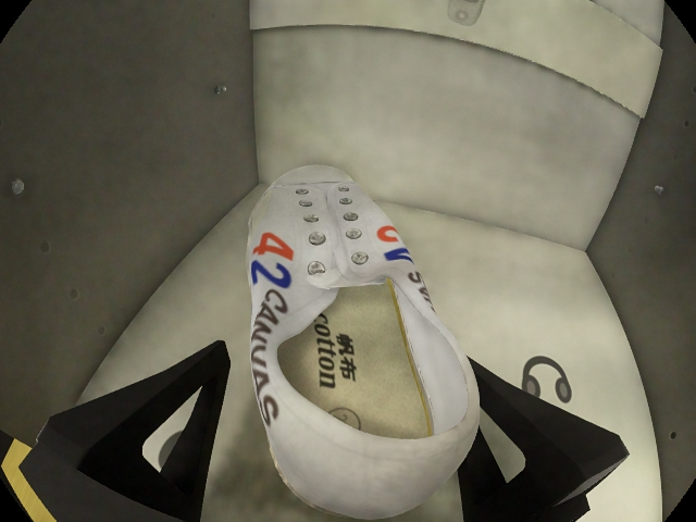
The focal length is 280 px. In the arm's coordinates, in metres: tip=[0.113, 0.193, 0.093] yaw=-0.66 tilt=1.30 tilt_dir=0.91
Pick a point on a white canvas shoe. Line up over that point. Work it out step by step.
White canvas shoe: at (347, 374)
Spot straight below the gripper: (335, 376)
Error right in the picture ≈ 0.005 m
Error up in the picture ≈ 0.001 m
Picture right, in the arm's axes = (cos(yaw), sin(yaw)) = (cos(-0.66), sin(-0.66)) = (0.790, -0.613)
Picture up, in the arm's axes = (-sin(yaw), cos(yaw)) = (0.613, 0.790)
Move = error right × picture right + error up × picture up = 0.005 × (0.790, -0.613) + 0.001 × (0.613, 0.790) = (0.005, -0.002) m
New position = tip + move = (0.113, 0.193) + (0.005, -0.002) = (0.118, 0.191) m
Length of the move = √(0.005² + (-0.002)²) = 0.005 m
Lined up before moving (within 0.02 m)? 0.005 < 0.02, so yes
